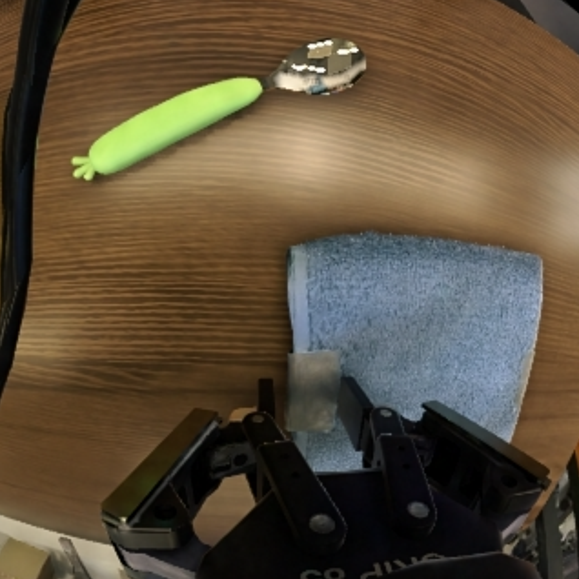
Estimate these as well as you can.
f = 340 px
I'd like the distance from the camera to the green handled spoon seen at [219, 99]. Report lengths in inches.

5.3 in

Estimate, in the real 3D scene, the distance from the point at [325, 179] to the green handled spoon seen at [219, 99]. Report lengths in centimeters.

6.3 cm

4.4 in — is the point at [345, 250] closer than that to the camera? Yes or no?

no

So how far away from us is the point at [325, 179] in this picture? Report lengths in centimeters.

16.2 cm

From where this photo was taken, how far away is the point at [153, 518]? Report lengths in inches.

2.5 in

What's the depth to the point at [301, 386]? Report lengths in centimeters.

17.0 cm

